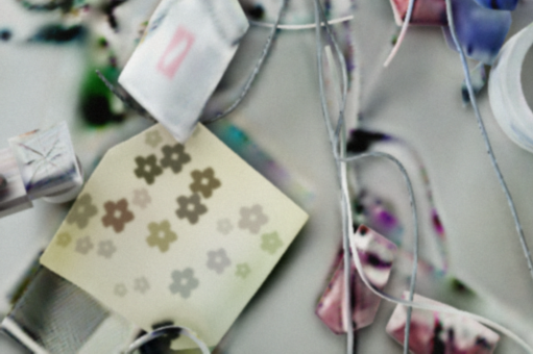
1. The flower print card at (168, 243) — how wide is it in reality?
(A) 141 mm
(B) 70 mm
A
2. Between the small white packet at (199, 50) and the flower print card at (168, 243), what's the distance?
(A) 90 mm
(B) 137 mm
B
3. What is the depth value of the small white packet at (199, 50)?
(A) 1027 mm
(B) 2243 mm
A
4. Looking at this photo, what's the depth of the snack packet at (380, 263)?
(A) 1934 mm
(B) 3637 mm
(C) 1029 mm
C
